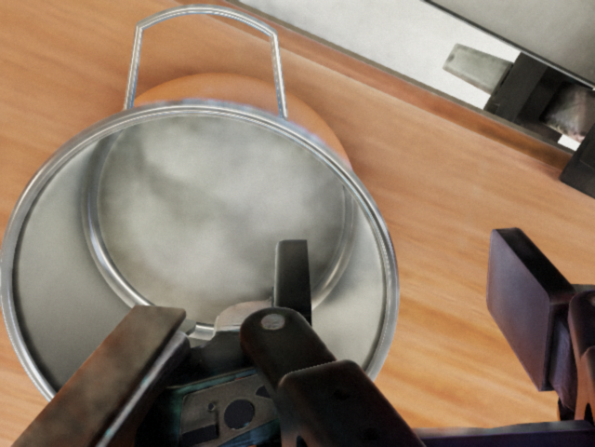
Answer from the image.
**Question:** Please tell me the depth of pixel <175, 368> as seen from the camera.
A. 0.112 m B. 0.038 m C. 0.065 m D. 0.193 m
**Answer:** A. 0.112 m

**Question:** How far does the camera sit from pixel <462, 69>?
A. 0.874 m B. 0.399 m
**Answer:** B. 0.399 m

**Question:** How far into the scene is pixel <498, 218>, counting from the camera?
A. 0.116 m B. 0.959 m C. 0.474 m D. 0.234 m
**Answer:** D. 0.234 m

